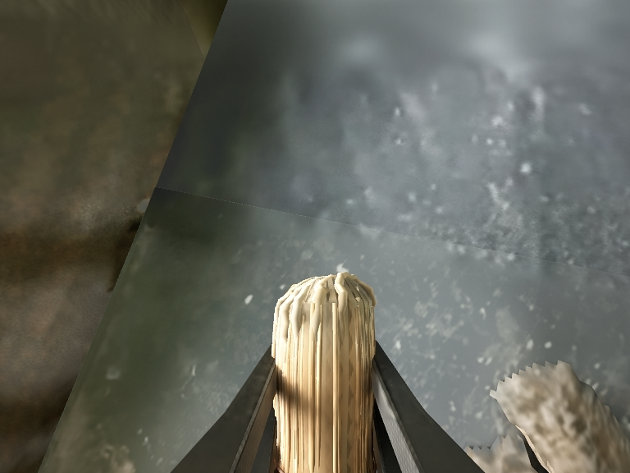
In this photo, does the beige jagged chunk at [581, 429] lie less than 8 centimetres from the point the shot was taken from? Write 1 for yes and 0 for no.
0

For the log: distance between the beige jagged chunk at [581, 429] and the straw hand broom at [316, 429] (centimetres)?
19.4

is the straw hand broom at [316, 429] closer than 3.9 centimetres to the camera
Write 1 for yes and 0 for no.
0

